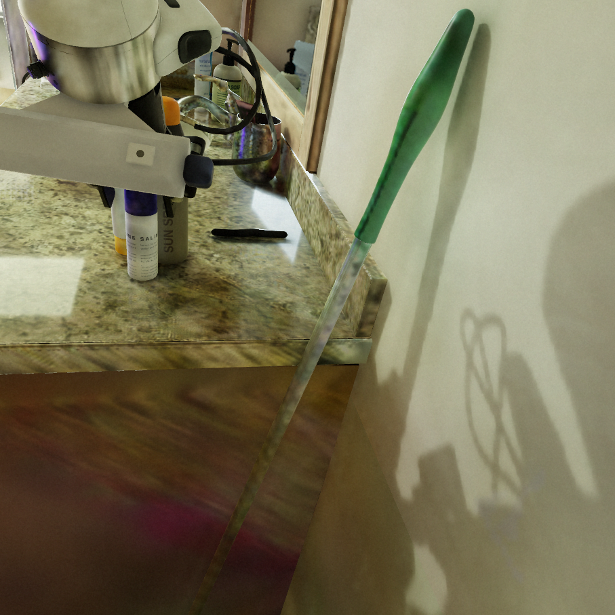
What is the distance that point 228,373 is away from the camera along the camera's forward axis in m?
0.550

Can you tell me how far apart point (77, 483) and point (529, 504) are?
525 millimetres

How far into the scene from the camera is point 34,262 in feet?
1.862

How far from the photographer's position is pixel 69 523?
64.0cm

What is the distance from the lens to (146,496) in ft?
2.112

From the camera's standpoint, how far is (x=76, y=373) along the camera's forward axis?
50.1cm

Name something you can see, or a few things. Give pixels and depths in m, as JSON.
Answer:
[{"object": "black razor", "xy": [226, 233], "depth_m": 0.696}, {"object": "bottle", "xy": [136, 257], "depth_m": 0.554}, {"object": "faucet", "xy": [228, 121], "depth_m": 1.067}]

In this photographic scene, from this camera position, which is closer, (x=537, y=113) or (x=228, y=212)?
(x=537, y=113)

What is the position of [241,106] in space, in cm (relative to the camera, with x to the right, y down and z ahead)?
(-11.1, -33.6, 81.6)

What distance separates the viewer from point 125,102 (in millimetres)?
349

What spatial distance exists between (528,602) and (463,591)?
78 millimetres

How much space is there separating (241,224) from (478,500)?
52.0 centimetres

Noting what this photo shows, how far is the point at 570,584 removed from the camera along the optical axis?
0.286m

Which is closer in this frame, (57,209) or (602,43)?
(602,43)

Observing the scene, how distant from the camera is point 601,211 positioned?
0.883 feet

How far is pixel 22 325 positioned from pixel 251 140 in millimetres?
508

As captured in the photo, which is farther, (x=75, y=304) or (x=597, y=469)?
(x=75, y=304)

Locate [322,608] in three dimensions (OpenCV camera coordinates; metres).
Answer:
(0.022, 0.453, 0.723)
